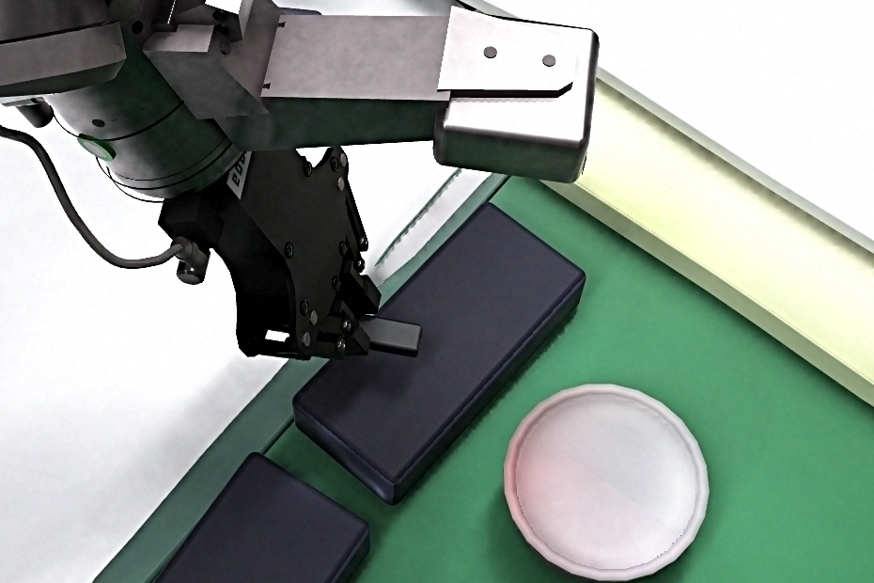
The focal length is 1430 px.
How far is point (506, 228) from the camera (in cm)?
67.1
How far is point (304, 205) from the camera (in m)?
0.539
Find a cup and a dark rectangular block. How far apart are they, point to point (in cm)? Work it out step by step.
Cup: pixel (628, 500), depth ≈ 60.1 cm
Dark rectangular block: pixel (520, 285), depth ≈ 65.7 cm
Gap across the image ≈ 9.8 cm
Depth gap = 65.7 - 60.1 = 5.6 cm
Distance = √(gap across the image² + depth gap²) = √(9.8² + 5.6²) = 11.3 cm
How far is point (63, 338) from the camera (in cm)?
67.3
